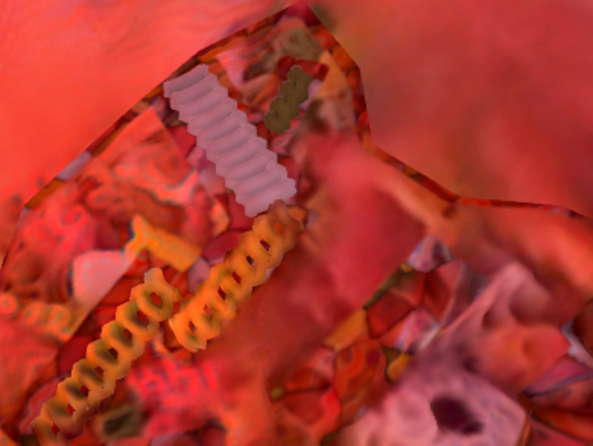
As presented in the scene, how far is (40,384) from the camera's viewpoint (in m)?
0.246

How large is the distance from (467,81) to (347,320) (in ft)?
0.224

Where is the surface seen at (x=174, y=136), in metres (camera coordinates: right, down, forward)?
(-0.038, -0.027, 0.262)

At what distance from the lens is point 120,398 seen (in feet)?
0.791

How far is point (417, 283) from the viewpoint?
21.8 cm

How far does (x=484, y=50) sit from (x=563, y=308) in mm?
67

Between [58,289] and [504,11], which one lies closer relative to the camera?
[504,11]

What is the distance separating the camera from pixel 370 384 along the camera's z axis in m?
0.210

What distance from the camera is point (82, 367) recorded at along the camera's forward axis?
22.9 centimetres

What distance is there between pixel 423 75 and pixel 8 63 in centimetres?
10.2

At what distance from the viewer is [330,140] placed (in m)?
0.243

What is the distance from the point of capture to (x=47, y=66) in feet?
0.719

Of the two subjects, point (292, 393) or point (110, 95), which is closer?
point (292, 393)

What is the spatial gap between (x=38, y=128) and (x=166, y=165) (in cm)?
4.2

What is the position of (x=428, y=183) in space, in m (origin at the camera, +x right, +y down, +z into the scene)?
(0.036, -0.011, 0.230)

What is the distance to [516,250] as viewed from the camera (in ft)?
0.704

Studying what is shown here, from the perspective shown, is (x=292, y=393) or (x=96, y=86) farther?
(x=96, y=86)
